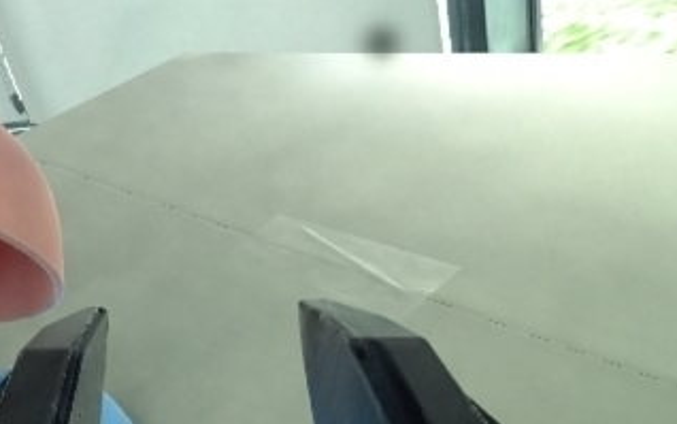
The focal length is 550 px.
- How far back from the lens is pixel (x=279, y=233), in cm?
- That's 44.3 cm.
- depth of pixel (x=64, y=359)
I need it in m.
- I'd estimate 0.065 m.
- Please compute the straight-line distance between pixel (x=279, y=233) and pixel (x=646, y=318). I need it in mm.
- They're about 217 mm apart.
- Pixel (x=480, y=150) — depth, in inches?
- About 20.2 in.
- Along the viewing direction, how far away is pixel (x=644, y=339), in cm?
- The camera is 33.3 cm from pixel (x=644, y=339).
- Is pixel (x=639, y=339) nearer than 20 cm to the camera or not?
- nope
